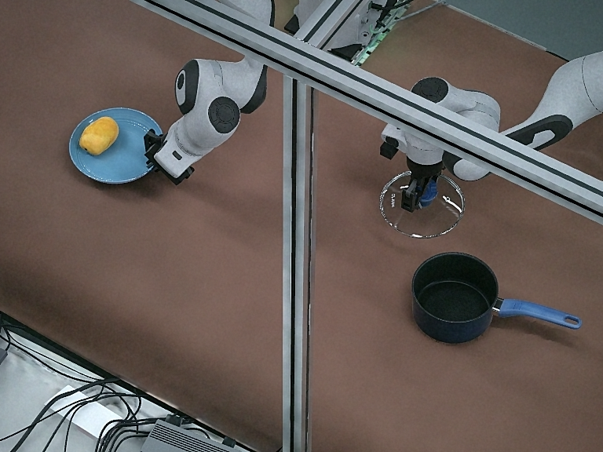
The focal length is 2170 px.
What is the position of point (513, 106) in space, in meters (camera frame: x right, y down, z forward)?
(0.454, -0.257, 4.657)

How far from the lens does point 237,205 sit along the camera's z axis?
4491 millimetres

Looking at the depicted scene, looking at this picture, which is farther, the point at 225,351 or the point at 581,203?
the point at 225,351

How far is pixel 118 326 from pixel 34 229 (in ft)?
0.990

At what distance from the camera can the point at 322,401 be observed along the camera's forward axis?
420.2 cm

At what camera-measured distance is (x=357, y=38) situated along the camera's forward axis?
4730 mm

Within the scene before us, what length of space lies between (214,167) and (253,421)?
0.634 meters

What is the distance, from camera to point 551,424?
13.686ft

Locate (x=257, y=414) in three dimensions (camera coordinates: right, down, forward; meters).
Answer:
(-0.084, 0.364, 4.183)

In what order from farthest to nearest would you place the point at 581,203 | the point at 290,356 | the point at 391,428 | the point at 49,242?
the point at 49,242 → the point at 391,428 → the point at 290,356 → the point at 581,203

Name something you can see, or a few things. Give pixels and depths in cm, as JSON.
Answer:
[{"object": "dark blue pot", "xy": [438, 297], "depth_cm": 434.7}, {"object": "yellow potato", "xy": [97, 140], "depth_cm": 450.7}]

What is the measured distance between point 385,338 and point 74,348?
61.4cm

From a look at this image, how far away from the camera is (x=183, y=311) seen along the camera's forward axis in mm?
4329

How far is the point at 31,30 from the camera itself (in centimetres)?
478.6

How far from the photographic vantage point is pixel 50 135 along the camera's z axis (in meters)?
4.604

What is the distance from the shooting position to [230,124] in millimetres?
4216

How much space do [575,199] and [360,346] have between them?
1295 mm

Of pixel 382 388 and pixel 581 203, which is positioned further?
pixel 382 388
